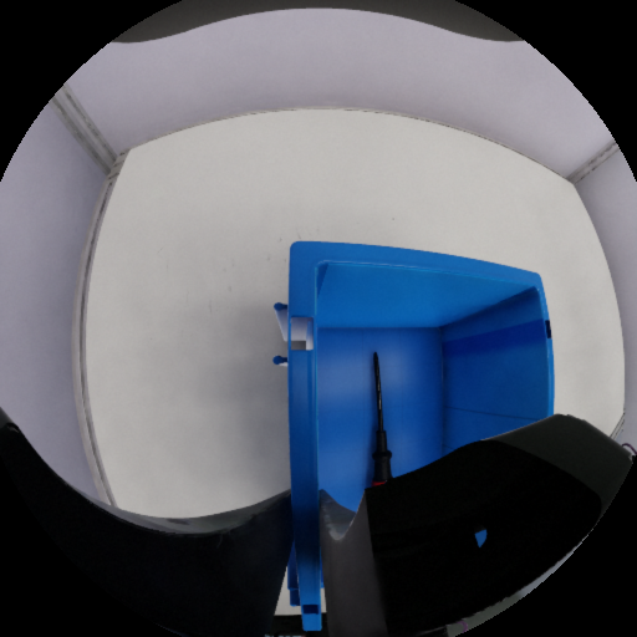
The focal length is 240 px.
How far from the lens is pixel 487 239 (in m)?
0.24

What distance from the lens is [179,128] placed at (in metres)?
0.26

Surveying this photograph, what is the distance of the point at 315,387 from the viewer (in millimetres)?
75

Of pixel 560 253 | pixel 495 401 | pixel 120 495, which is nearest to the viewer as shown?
pixel 495 401

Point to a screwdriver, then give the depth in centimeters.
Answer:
[381, 439], 16.4 centimeters

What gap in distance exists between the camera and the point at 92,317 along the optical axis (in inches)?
7.35

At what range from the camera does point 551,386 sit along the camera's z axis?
3.38 inches

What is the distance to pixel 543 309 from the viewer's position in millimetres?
95

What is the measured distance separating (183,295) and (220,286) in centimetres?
3.9

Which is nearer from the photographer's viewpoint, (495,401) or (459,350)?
(495,401)

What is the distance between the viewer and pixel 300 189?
22.9cm

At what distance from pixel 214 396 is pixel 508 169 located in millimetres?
570

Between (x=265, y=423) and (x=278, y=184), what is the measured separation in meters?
0.24

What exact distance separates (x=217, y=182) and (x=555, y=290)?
501 mm

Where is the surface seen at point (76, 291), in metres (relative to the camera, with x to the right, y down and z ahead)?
(-0.359, -0.040, 0.222)

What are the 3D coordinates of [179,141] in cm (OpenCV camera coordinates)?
(-20.3, -25.9, 23.8)

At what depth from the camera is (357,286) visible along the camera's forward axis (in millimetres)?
107

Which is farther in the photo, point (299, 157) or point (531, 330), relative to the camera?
point (299, 157)
